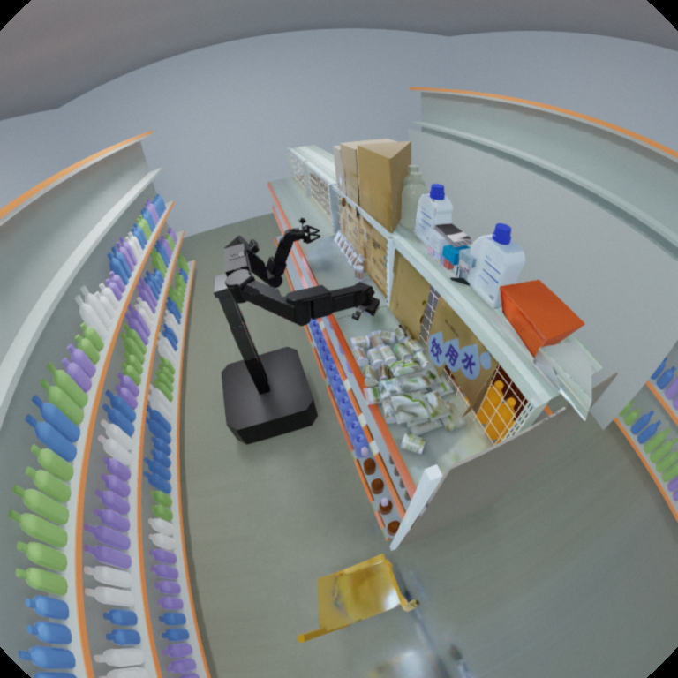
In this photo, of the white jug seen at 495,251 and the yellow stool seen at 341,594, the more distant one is the yellow stool.
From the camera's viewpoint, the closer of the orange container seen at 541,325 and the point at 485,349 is the orange container seen at 541,325.
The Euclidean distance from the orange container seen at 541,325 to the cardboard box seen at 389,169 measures 82.3 cm.
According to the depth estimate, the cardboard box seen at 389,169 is 112.5 cm from the camera.
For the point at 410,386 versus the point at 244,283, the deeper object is the point at 244,283.
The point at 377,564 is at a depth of 124.1 cm.
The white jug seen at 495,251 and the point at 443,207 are 35.9 cm apart.
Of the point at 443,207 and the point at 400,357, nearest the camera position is the point at 443,207.
